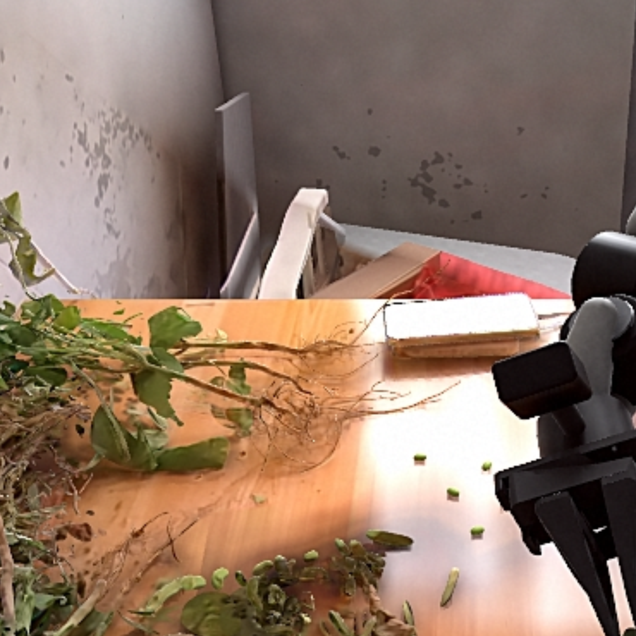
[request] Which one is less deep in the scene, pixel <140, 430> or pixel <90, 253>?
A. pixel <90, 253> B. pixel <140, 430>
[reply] B. pixel <140, 430>
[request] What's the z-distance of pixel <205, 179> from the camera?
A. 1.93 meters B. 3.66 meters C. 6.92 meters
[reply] A. 1.93 meters
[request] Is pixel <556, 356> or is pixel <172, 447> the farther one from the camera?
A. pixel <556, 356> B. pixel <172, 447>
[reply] B. pixel <172, 447>
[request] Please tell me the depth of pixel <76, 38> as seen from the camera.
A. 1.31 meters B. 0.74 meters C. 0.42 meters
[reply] A. 1.31 meters
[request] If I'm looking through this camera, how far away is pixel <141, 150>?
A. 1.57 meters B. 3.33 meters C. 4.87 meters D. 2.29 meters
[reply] A. 1.57 meters
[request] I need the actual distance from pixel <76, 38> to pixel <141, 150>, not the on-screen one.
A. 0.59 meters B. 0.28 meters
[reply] B. 0.28 meters
